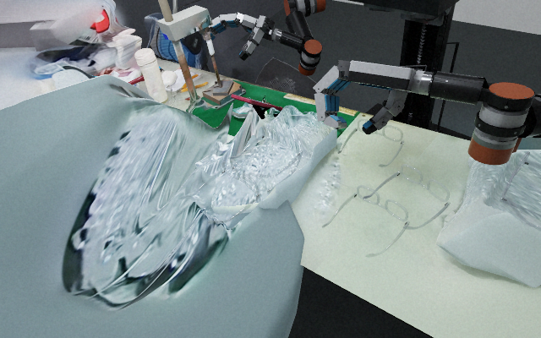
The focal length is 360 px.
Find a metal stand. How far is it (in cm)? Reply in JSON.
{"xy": [181, 24], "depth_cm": 101.4}
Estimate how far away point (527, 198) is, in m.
0.712
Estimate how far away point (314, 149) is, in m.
0.911
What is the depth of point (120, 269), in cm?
77.3
